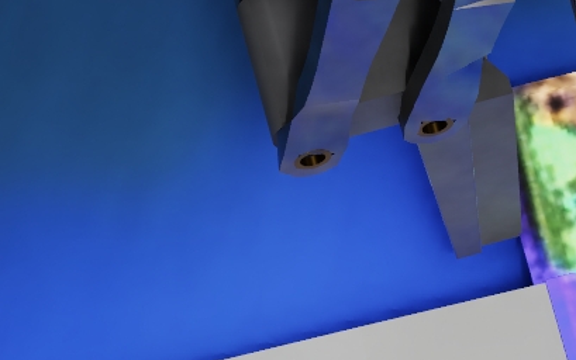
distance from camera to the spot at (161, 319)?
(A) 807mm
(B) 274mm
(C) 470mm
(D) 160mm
C

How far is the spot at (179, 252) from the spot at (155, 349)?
19mm

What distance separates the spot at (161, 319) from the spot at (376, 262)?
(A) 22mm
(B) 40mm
B

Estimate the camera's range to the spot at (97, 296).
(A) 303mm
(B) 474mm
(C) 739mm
B

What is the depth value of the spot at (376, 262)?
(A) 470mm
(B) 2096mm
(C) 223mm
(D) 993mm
A

